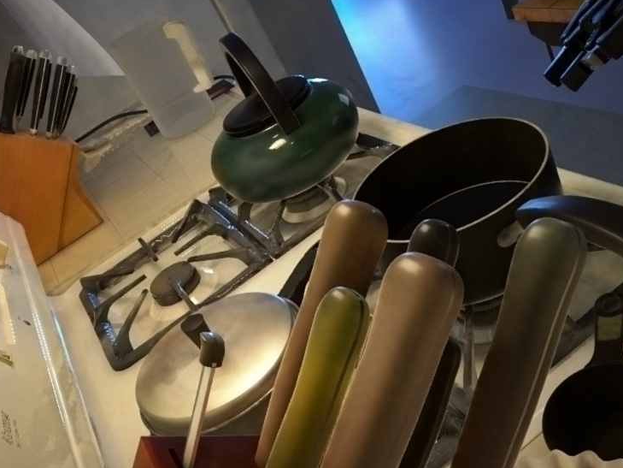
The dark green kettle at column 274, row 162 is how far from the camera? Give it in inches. ~35 inches
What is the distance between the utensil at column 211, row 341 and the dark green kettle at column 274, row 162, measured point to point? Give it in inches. ~25 inches
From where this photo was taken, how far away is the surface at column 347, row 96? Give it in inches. ~38 inches
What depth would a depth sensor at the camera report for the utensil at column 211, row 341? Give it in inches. ~12 inches
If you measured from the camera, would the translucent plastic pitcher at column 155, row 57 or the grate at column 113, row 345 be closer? The grate
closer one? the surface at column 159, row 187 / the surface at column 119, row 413 The surface at column 119, row 413
